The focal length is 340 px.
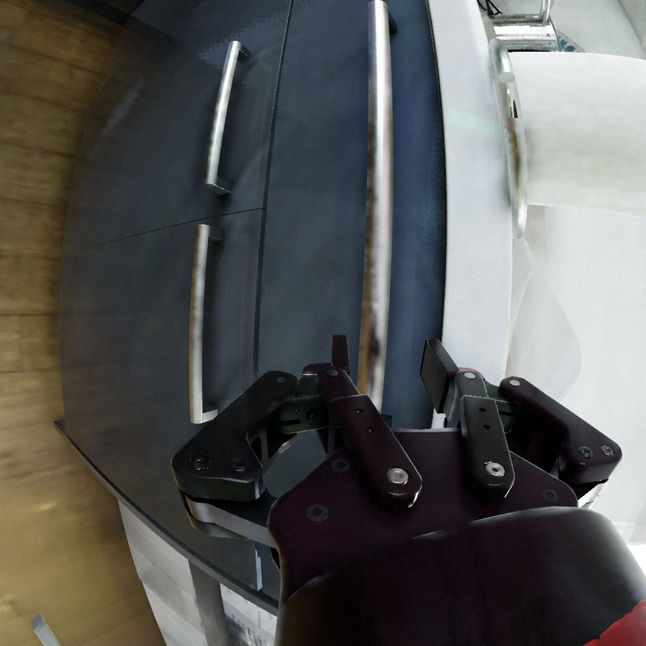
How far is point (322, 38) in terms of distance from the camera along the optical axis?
232 millimetres

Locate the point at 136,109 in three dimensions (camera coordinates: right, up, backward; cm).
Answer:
(-29.6, 34.0, -40.0)

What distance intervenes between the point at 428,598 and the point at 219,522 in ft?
0.208

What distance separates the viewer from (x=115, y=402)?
1.368ft

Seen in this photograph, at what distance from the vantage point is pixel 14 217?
1.720 ft

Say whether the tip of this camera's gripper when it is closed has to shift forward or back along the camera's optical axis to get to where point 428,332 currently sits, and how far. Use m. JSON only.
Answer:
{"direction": "forward", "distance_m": 0.032}

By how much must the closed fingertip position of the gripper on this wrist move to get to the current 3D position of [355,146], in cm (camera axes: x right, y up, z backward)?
(-0.7, 14.5, -5.2)

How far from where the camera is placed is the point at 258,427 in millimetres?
97

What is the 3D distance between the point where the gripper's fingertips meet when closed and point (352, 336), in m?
0.060

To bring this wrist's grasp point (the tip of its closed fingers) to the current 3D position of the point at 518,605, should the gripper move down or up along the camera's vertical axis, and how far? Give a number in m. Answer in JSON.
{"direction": "down", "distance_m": 0.016}

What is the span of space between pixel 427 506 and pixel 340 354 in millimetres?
83

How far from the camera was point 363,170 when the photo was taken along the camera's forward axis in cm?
22.0

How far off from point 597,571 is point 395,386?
19.0 centimetres

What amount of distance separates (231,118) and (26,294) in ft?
2.289

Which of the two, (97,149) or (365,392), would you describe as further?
(97,149)

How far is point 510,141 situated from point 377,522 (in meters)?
0.168

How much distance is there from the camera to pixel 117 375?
0.406m

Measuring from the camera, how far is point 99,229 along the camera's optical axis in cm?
44.1

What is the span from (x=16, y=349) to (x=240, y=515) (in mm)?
866

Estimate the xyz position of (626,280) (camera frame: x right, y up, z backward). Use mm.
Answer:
(718, 101, -558)

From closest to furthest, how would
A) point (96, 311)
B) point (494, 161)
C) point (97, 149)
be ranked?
1. point (494, 161)
2. point (96, 311)
3. point (97, 149)

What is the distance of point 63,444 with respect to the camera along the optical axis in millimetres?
668

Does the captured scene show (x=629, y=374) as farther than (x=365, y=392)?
Yes

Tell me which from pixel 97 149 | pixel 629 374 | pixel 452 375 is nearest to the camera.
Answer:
pixel 452 375

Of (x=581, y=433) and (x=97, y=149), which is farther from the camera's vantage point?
(x=97, y=149)

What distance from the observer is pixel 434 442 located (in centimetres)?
9.0

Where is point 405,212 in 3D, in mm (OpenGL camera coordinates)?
(54, 72, -207)
